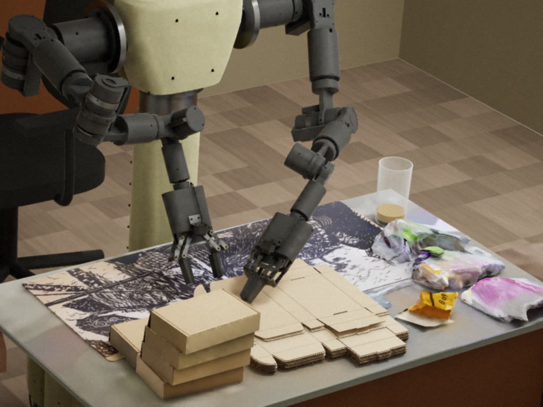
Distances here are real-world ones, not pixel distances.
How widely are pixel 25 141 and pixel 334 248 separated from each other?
1357mm

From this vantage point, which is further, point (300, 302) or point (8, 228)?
point (8, 228)

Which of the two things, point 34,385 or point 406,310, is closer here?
point 406,310

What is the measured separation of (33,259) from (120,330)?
1713 millimetres

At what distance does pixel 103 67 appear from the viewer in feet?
15.16

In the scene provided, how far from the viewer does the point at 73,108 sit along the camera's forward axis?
5507mm

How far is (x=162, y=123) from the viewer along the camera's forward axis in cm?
444.9

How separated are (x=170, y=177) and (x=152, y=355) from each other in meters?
0.53

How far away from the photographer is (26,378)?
5.16 metres

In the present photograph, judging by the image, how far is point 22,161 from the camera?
5693 millimetres

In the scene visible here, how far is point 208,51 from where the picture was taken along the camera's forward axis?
4.70 meters

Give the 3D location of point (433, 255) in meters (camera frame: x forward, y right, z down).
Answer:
(4.702, 0.371, 0.119)

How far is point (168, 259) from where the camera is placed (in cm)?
450.2

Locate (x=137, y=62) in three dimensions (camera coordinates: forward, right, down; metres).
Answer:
(4.641, -0.304, -0.318)

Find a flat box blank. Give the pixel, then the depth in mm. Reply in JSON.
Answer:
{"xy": [301, 346], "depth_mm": 4310}

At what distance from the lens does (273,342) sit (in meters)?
4.32

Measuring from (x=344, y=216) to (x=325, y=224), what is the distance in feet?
0.23

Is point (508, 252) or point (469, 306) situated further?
point (508, 252)

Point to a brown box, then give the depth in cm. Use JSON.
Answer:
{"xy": [182, 326], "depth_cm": 406.4}
